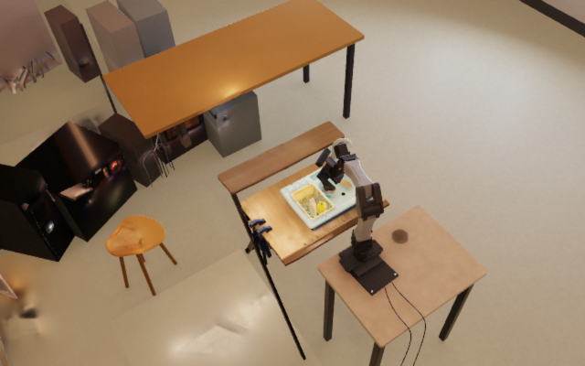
<question>Compare the depth of the spot at pixel x=357, y=166 and the blue clamp @ x=263, y=245. Which is farther?</question>
<answer>blue clamp @ x=263, y=245</answer>
<question>Between the blue clamp @ x=263, y=245 and the yellow dish rack @ x=295, y=197, how far is it, in feet?</question>
<answer>0.9</answer>
<question>distance camera the yellow dish rack @ x=295, y=197
Use feet.</question>
<answer>7.9</answer>
<question>the depth at the stool @ x=146, y=236, in feet?</question>
<answer>9.0</answer>
